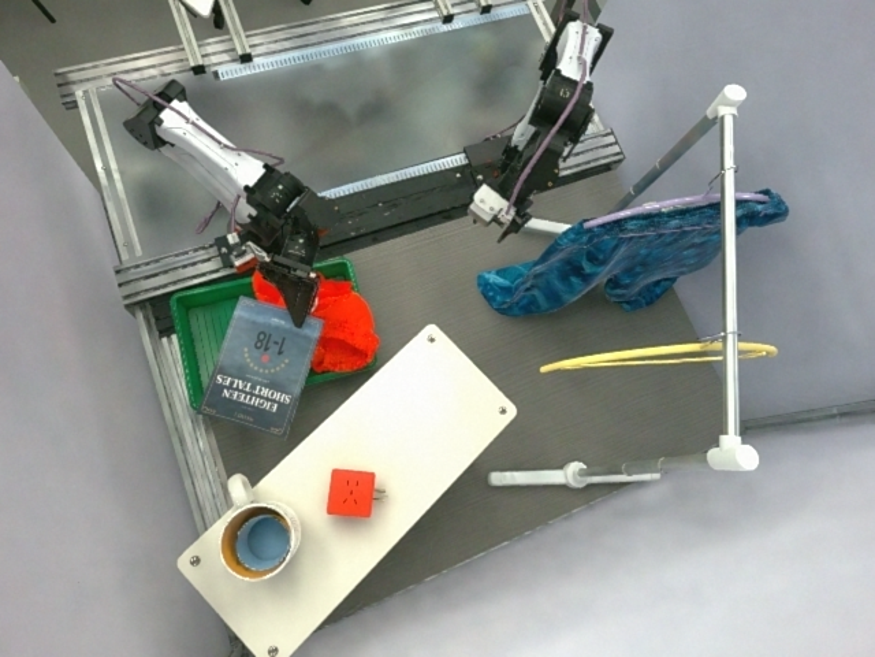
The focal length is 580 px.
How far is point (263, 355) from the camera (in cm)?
97.1
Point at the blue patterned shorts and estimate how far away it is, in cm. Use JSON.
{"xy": [585, 258], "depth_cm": 108.9}
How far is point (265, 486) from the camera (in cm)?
82.4
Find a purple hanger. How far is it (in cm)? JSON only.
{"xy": [714, 196], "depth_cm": 91.6}
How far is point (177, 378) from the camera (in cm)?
119.2
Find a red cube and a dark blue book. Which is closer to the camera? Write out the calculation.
Red cube: pixel (346, 487), depth ≈ 78.3 cm
Dark blue book: pixel (256, 363), depth ≈ 96.6 cm
Compare the depths: 78.3 < 96.6
Closer to the camera: red cube
